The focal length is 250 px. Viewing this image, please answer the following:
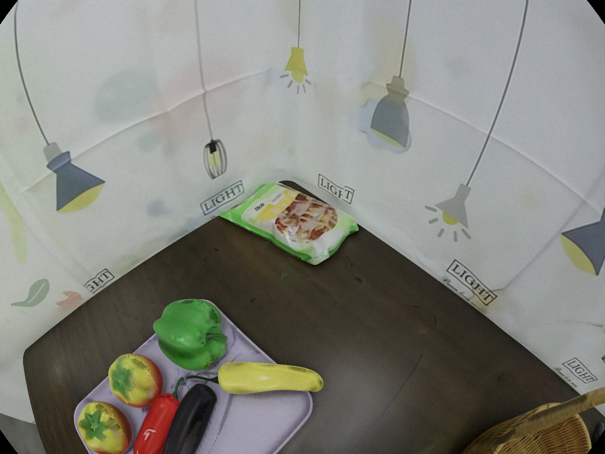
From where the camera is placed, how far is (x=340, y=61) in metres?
0.31

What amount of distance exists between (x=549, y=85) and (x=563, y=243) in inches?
6.80

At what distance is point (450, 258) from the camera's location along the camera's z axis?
337 mm

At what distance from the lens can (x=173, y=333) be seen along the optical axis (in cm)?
23.2

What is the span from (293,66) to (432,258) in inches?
15.67

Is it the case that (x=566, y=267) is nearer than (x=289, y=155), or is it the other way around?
(x=566, y=267)

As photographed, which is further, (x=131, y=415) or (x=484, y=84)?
(x=131, y=415)

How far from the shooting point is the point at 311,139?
1.465 ft

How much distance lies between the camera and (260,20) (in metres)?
0.30

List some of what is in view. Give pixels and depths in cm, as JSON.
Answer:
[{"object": "green food bag", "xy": [298, 234], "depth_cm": 40.1}, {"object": "yellow long pepper", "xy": [247, 379], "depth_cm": 23.4}, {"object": "yellow red tomato", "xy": [136, 390], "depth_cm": 19.2}, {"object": "green bell pepper", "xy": [178, 338], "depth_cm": 22.9}, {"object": "red chili pepper", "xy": [156, 414], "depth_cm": 19.1}, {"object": "dark purple eggplant", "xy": [186, 421], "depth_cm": 19.2}]

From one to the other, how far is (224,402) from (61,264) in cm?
30.8

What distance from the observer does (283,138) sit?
478mm

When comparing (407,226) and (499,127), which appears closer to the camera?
(499,127)

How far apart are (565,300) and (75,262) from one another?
2.258ft

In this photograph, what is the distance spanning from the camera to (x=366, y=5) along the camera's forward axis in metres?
0.23

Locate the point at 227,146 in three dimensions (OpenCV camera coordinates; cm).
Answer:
(-12.4, -13.4, 39.0)

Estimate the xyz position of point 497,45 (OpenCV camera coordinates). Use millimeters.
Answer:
(193, -179, 146)

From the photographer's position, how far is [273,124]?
1.473ft
